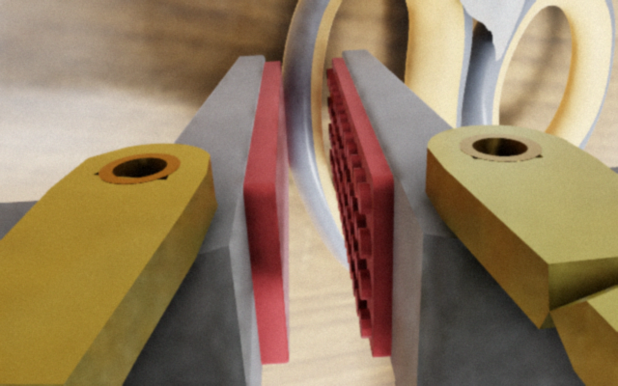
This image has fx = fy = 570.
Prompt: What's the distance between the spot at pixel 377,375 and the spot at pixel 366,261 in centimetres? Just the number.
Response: 13.6

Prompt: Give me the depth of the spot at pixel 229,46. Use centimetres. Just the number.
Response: 11.1

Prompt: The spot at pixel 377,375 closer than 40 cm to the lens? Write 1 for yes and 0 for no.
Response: 1

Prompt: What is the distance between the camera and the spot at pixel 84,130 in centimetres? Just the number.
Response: 10.6

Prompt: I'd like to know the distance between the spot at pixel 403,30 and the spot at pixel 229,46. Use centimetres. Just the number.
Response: 4.1

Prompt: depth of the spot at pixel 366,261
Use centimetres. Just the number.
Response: 6.3

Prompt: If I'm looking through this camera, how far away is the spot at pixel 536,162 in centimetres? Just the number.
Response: 4.0

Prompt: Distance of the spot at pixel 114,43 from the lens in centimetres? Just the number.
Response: 10.1

